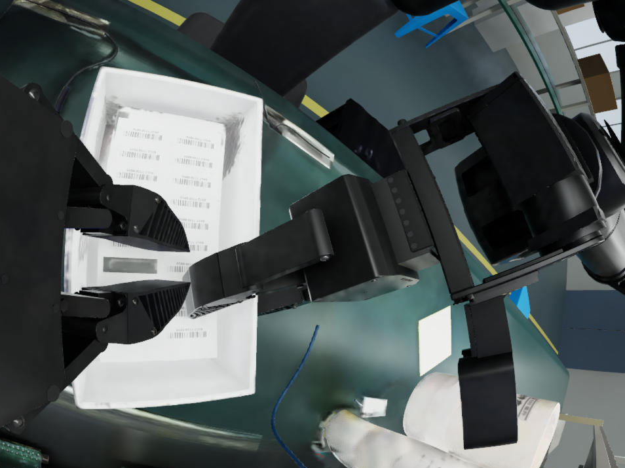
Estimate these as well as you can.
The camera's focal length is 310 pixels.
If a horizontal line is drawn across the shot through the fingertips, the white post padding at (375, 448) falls below it.
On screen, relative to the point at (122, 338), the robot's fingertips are higher.
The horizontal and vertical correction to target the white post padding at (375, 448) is 14.2 cm to the right and 18.1 cm down.
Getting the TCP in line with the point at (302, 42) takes 6.1 cm to the right and 34.4 cm up.
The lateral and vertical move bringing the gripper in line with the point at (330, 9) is 10.7 cm to the right and 34.6 cm up.
